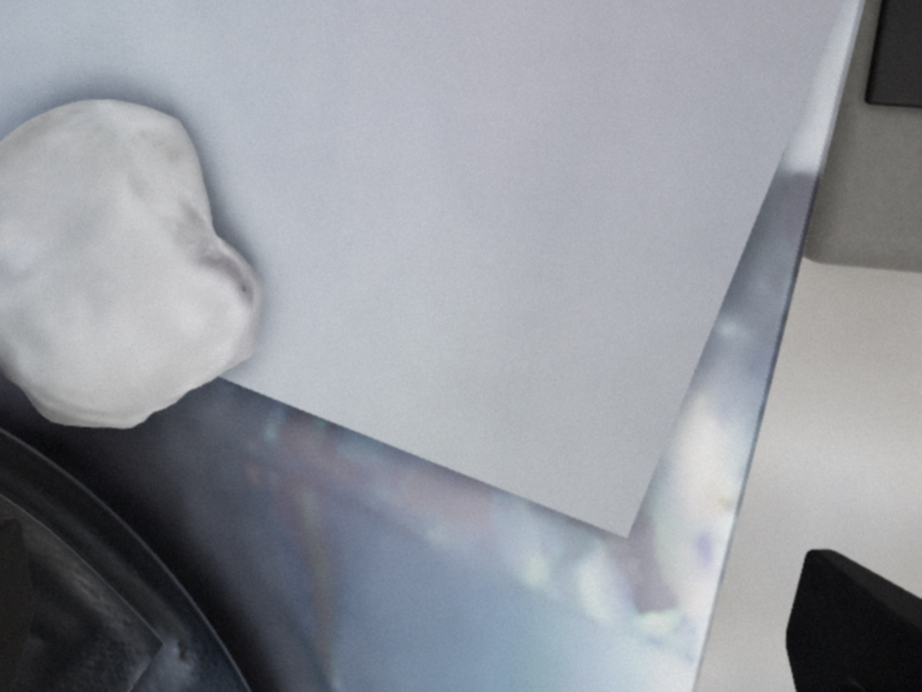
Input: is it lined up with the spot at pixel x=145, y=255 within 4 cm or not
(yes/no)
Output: no
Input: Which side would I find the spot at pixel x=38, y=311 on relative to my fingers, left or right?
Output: Looks like left.
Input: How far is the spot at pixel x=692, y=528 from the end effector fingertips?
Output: Around 19.9 cm, I'd say.
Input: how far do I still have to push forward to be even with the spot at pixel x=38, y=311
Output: 14.0 cm from the fingertips.
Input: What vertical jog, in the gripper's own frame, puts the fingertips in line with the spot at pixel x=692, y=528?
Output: The TCP, moving up or down in the gripper's frame to center on the spot at pixel x=692, y=528, needs to go 10.8 cm down.
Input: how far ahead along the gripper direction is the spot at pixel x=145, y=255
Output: It's 14.9 cm.
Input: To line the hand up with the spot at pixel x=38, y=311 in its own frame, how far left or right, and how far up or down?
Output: It's 10.1 cm to the left and 3.3 cm down in the gripper's frame.
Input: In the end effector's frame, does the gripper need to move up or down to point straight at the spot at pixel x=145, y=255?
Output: In the end effector's frame, pointing straight at the spot at pixel x=145, y=255 requires the gripper to move down.
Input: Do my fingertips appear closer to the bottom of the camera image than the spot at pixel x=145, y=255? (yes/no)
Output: Yes.
